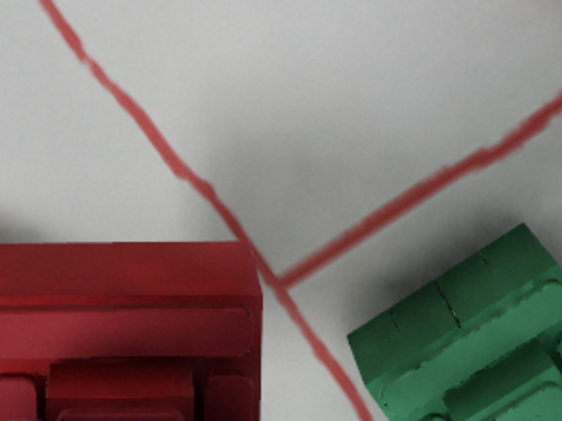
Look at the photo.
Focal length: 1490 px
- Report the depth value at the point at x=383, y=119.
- 0.222 m, roughly.
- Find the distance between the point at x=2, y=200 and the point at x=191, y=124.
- About 0.030 m, straight-line.
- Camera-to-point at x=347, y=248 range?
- About 0.228 m.
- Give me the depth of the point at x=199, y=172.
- I'd say 0.222 m.
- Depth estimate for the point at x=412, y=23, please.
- 0.219 m or so.
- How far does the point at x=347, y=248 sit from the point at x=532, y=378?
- Straight line: 0.037 m.
